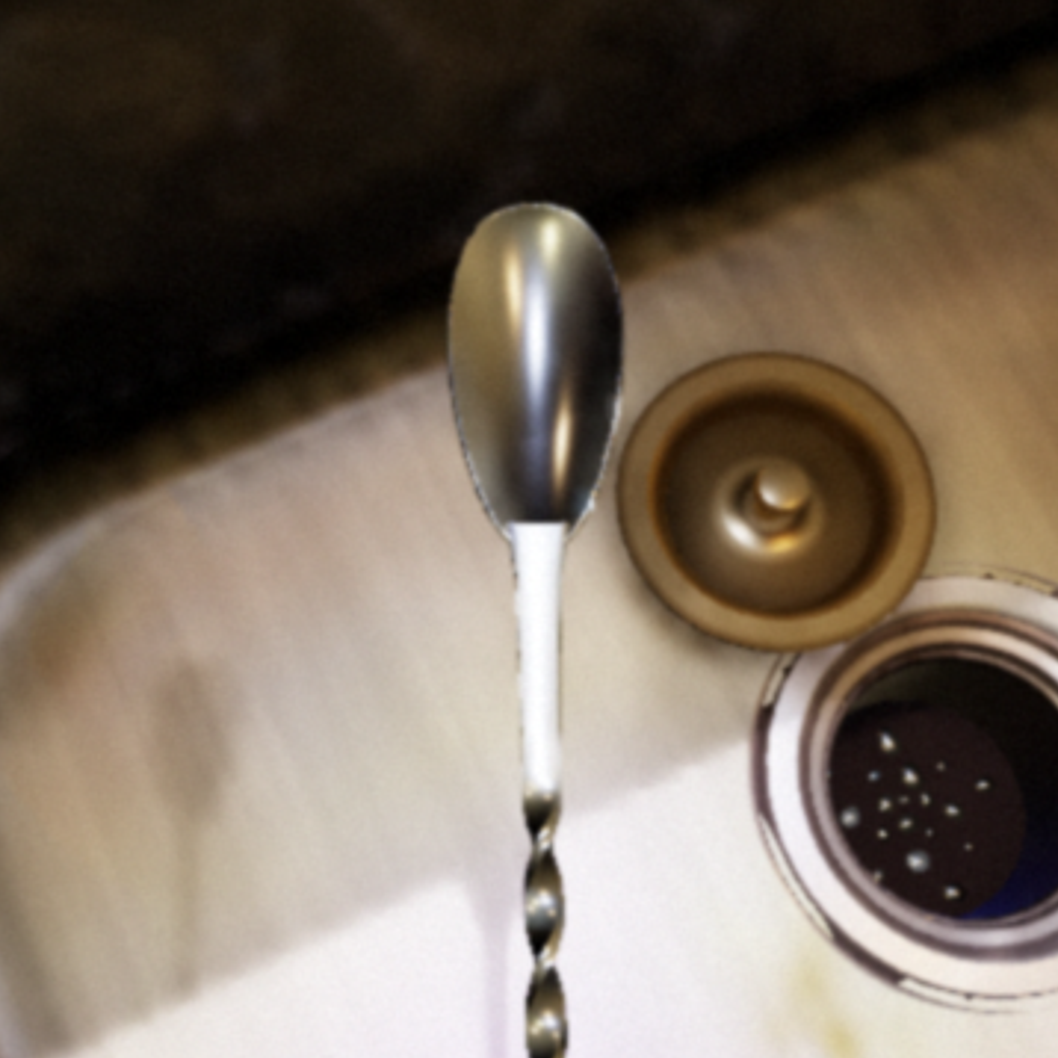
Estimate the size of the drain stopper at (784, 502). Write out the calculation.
Actual size: about 8.2 cm
Endpoints: (615, 502), (936, 502)
Size in pixels = 936 - 615 = 321 px
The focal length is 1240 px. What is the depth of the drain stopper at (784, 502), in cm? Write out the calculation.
Distance = focal length * actual size / size in pixels = 1240 * 8.2 / 321 = 31.7 cm
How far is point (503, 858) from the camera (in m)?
0.307
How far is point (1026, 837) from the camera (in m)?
0.356
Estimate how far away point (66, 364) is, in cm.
29.4
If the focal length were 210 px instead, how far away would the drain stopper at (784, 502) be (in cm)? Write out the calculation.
Distance = focal length * actual size / size in pixels = 210 * 8.2 / 321 = 5.4 cm
